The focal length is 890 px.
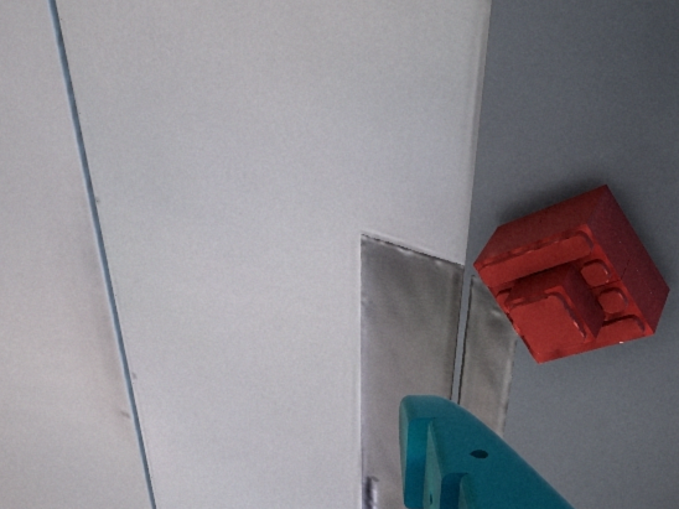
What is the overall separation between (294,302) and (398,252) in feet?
0.160

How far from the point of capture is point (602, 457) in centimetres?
26.2

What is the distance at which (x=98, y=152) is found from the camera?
0.979 ft

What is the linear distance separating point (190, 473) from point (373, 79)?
216 millimetres

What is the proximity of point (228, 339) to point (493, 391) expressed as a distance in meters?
0.101

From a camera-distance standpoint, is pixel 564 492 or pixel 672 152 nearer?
pixel 672 152

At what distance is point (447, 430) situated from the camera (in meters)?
0.086

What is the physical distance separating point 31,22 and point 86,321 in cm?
12.6

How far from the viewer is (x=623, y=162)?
210 mm

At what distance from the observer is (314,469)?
33.7cm

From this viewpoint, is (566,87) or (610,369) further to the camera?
(610,369)

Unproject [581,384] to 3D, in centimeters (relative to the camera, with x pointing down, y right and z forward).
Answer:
(3.6, 6.8, 25.1)

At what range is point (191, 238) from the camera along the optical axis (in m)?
0.299

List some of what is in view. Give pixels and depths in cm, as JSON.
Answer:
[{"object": "red toy brick", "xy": [585, 274], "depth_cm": 20.5}]

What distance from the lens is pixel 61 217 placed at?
0.326 meters

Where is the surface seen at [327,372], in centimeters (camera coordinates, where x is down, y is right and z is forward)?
(4.0, -0.4, 30.3)

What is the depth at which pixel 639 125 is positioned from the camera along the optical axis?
20.3 centimetres

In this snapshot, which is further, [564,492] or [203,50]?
[564,492]
